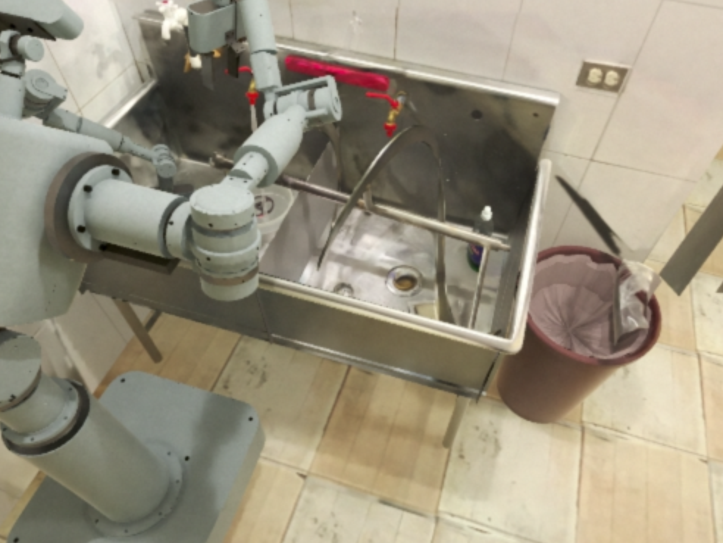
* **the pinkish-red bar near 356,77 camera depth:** 1.46 m
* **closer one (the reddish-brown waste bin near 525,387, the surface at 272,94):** The surface at 272,94
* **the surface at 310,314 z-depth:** 1.34 m
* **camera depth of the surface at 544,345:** 1.47 m
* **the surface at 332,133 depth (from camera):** 1.48 m
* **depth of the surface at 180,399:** 1.62 m
